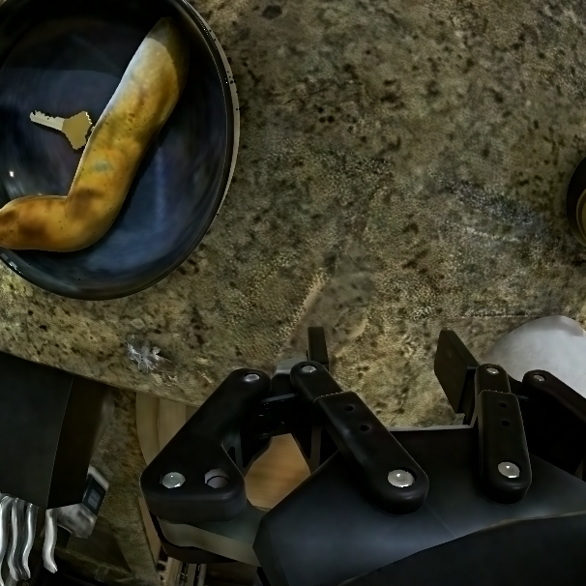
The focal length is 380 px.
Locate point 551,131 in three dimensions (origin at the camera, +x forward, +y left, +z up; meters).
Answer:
(0.198, -0.175, 0.114)

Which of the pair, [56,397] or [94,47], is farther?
[56,397]

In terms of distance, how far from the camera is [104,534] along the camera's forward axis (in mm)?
1099

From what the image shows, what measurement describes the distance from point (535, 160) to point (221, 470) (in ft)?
0.859

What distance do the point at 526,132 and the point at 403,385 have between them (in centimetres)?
22.7

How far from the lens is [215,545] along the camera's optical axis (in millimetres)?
69

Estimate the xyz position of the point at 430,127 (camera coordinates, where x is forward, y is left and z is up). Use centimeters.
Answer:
(20.9, -8.5, 10.5)

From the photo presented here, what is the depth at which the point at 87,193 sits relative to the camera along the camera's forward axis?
0.187 m

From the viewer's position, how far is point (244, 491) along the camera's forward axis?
72 mm

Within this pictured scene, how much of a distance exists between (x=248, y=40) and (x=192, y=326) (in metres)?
0.211

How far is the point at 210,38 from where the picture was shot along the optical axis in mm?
133

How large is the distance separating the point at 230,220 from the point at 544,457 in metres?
0.221

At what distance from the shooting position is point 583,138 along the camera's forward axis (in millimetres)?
197

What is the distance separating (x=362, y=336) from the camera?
28.8cm

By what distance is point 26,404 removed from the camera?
0.342m

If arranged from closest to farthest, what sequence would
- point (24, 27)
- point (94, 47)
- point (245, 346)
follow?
1. point (24, 27)
2. point (94, 47)
3. point (245, 346)

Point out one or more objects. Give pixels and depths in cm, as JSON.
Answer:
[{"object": "keys", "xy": [81, 131], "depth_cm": 20.1}]

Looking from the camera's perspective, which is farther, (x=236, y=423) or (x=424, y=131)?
(x=424, y=131)
